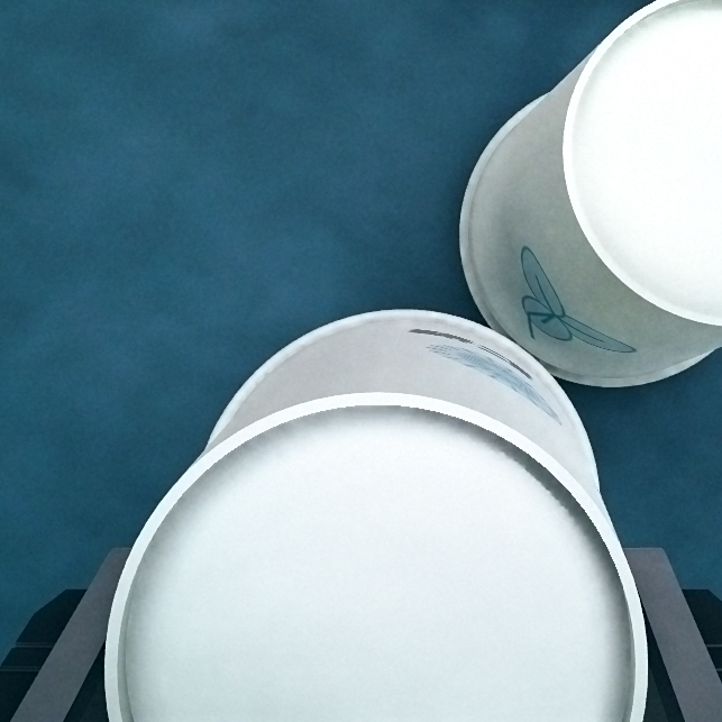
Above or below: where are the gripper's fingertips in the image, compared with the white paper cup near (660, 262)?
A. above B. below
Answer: B
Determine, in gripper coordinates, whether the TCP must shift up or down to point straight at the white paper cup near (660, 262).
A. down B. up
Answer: B
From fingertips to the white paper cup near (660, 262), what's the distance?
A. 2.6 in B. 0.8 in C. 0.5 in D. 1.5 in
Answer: A
